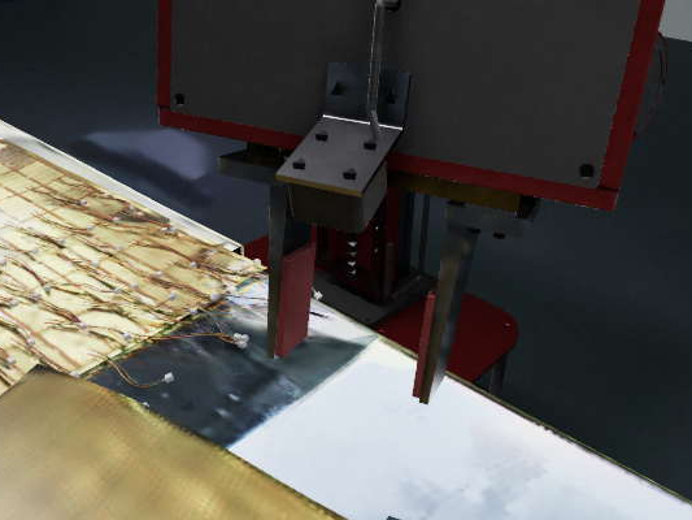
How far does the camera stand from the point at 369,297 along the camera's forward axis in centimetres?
117.5

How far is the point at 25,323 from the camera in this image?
458 mm

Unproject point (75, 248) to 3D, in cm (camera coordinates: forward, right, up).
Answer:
(54.2, -20.7, 0.8)

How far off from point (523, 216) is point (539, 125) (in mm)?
30

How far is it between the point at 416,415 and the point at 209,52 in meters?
0.237

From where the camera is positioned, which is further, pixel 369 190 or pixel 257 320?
pixel 257 320

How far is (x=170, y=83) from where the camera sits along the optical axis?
0.248 m

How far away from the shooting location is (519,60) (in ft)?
0.660

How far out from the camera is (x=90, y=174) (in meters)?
0.661

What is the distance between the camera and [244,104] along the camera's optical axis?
239 millimetres

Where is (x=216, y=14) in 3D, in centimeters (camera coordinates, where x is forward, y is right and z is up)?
(23.4, -4.3, 8.1)

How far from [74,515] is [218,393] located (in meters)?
0.137

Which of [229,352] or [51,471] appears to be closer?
[51,471]

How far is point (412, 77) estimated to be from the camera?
0.704ft

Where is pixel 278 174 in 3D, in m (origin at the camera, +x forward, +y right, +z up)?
(0.204, -0.020, 0.025)

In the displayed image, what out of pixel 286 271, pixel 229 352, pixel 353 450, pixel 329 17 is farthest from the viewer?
pixel 229 352

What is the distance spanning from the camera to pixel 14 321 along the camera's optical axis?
46.0 cm

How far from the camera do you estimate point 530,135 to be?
0.206 metres

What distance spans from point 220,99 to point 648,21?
137 mm

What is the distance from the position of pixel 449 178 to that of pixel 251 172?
0.073 metres

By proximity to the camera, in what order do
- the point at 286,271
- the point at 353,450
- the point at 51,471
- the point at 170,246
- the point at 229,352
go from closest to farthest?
the point at 286,271, the point at 51,471, the point at 353,450, the point at 229,352, the point at 170,246

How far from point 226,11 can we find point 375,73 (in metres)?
0.060

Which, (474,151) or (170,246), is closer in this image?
(474,151)
